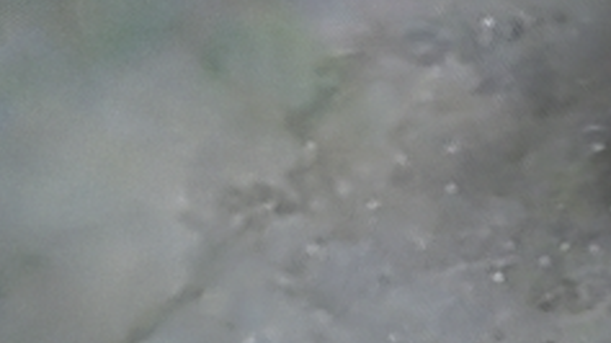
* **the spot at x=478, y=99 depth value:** 114.3 cm
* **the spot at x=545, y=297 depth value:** 110.7 cm
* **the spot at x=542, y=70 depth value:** 114.9 cm
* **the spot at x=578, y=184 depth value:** 112.8 cm
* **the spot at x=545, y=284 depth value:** 110.9 cm
